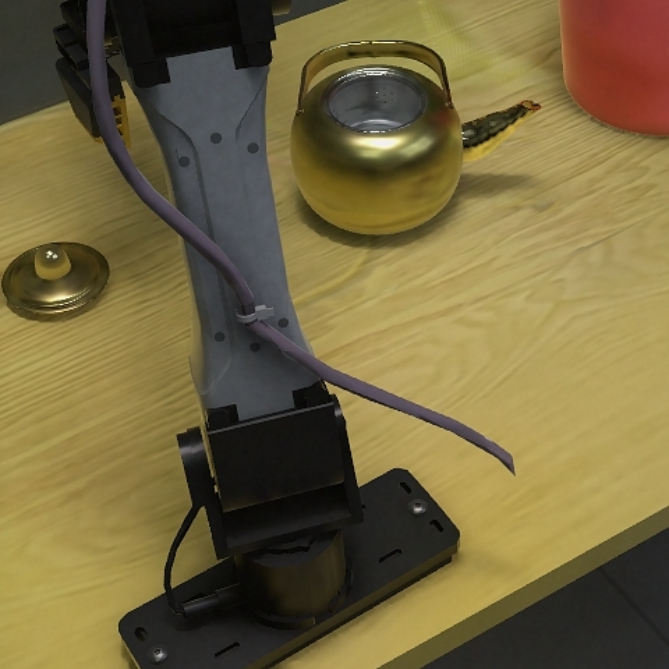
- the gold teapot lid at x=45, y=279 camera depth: 98.0 cm.
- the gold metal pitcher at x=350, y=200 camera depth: 98.7 cm.
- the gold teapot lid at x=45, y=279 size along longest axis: 7.7 cm.
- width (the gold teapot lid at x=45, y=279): 5.2 cm.
